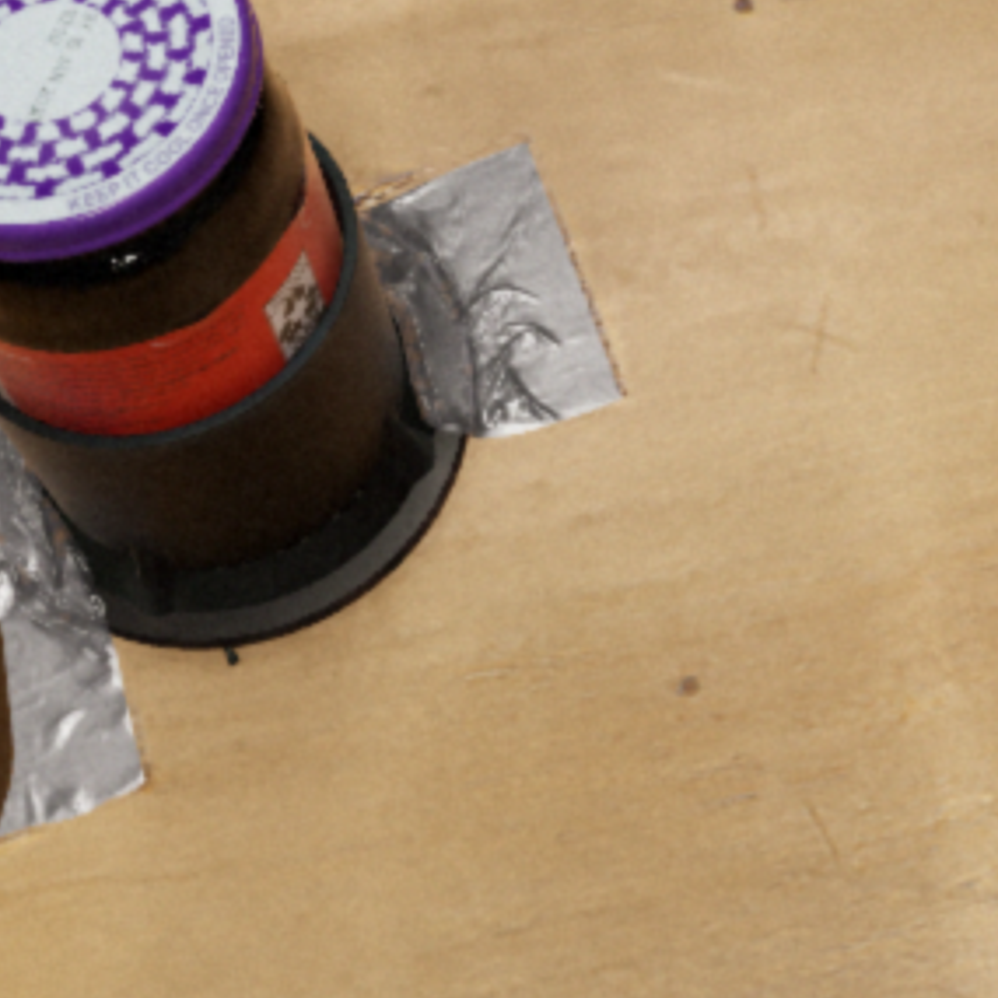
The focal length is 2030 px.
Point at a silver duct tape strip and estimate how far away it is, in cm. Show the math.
Position in the image: (474, 365)
Endpoints: (402, 333), (573, 270)
Size in pixels = √((573 − 402)² + (333 − 270)²) = 182 px
Physical size ≈ 4.2 cm
Depth = focal length × physical size ÷ size in pixels = 2030 × 4.2 ÷ 182 = 46.8 cm
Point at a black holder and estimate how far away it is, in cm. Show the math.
Position in the image: (176, 551)
Endpoints: (56, 509), (398, 332)
Size in pixels = √((398 − 56)² + (509 − 332)²) = 385 px
Physical size ≈ 7.5 cm
Depth = focal length × physical size ÷ size in pixels = 2030 × 7.5 ÷ 385 = 39.5 cm
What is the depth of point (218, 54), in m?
0.32
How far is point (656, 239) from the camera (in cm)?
45.8
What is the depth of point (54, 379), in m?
0.35
